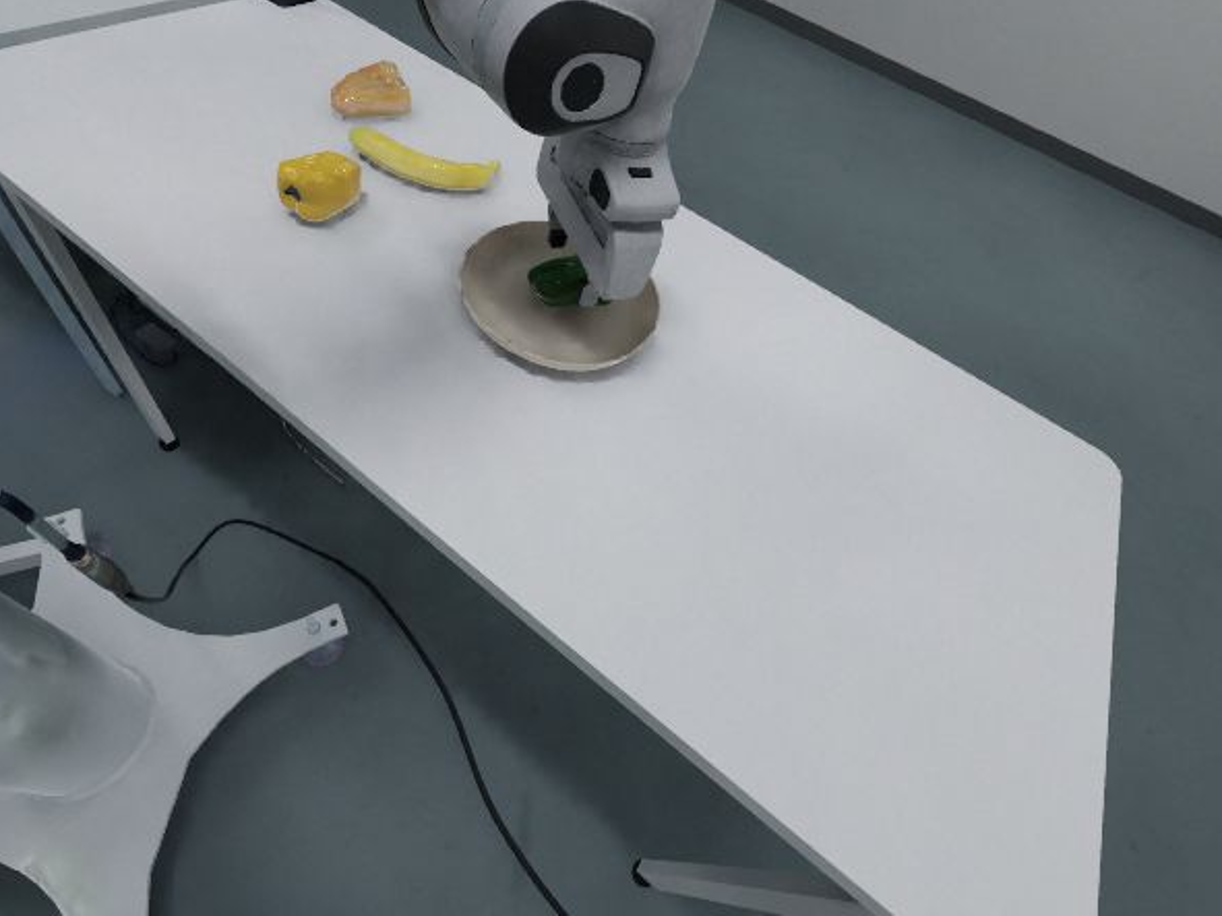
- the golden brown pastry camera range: 79.4 centimeters
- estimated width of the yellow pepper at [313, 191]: 9.0 centimeters
